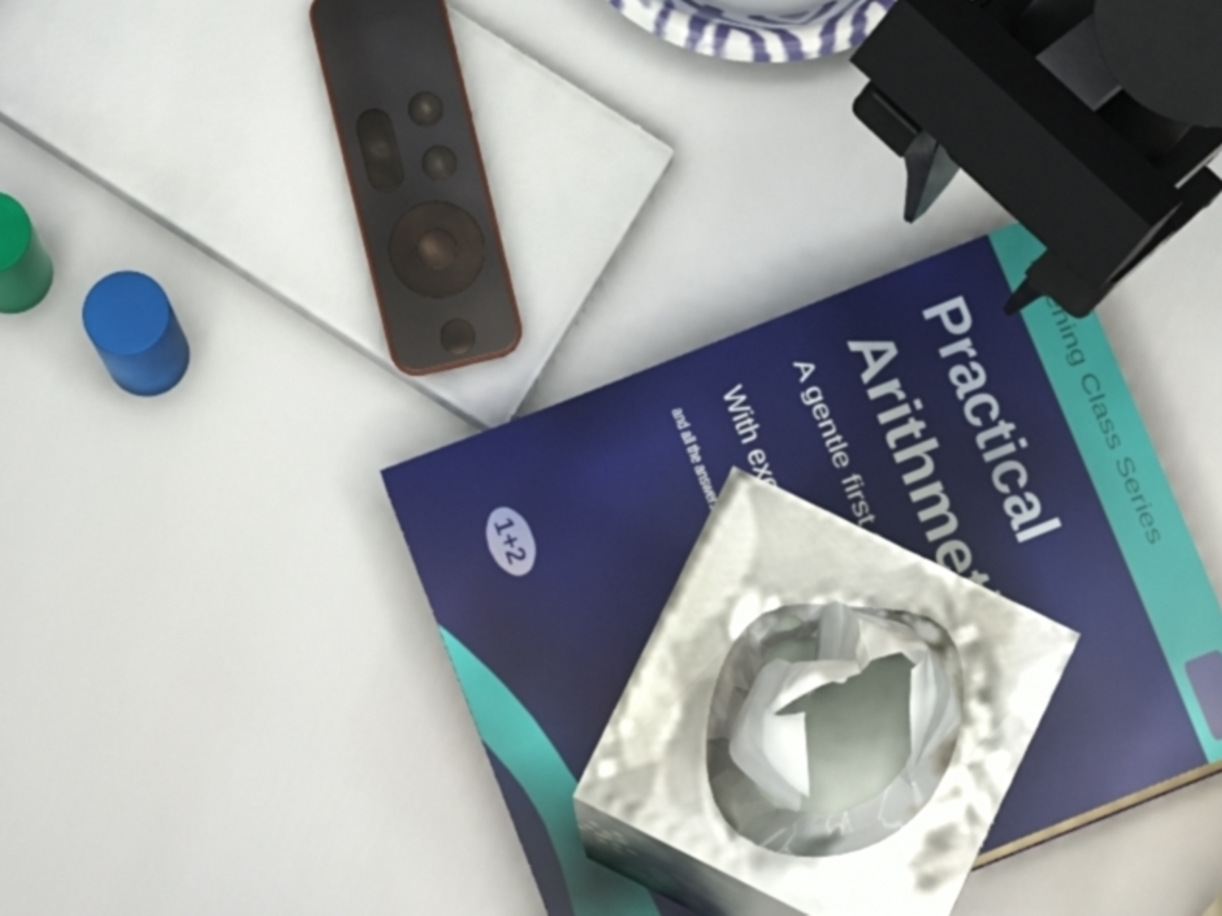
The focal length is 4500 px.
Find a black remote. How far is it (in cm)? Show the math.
Position in the image: (416, 114)
Edge pixels: (351, 188), (481, 157)
Span in the image = √((481 - 351)² + (188 - 157)²) = 134 px
Actual span ≈ 4.5 cm
Depth = focal length · actual span / span in the image = 4500 · 4.5 / 134 = 151.1 cm
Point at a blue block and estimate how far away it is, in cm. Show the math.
Position in the image: (148, 357)
Edge pixels: (97, 353), (175, 314)
Span in the image = √((175 - 97)² + (353 - 314)²) = 87 px
Actual span ≈ 2.8 cm
Depth = focal length · actual span / span in the image = 4500 · 2.8 / 87 = 144.8 cm
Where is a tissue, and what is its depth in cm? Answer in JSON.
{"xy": [770, 747], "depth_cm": 125.8}
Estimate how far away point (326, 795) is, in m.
1.485
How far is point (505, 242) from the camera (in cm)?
151.9
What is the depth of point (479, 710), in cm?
144.9
